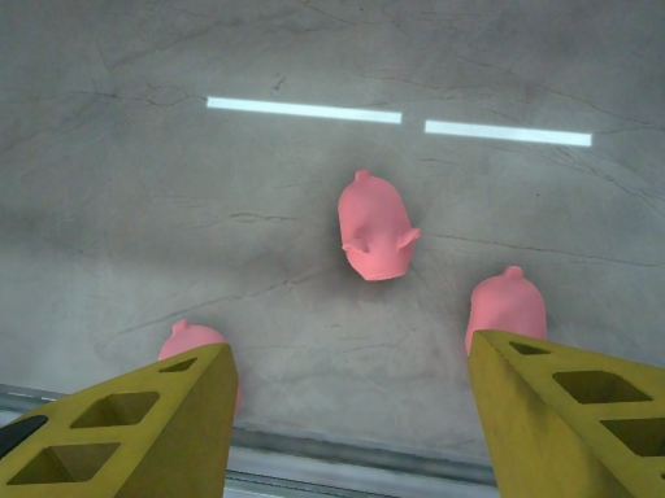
1. Does the spot at (274, 14) or the spot at (391, 431) sit farther from the camera? Tell me briefly.
The spot at (274, 14), it's more distant.
2. What's the depth to the pink plastic toy at (381, 230)? Tell me briefly.
Its depth is about 6.7 inches.
3. Need depth of the spot at (611, 31) from the camera. Tell me briefly.
It's 8.5 inches away.
4. Give the 3D distance separating the pink plastic toy at (381, 230) and the spot at (611, 31). Tell me briefly.
Estimated: 6.6 inches.
5. The spot at (386, 291) is how far from the camera? Tell me briefly.
Estimated at 7.6 inches.
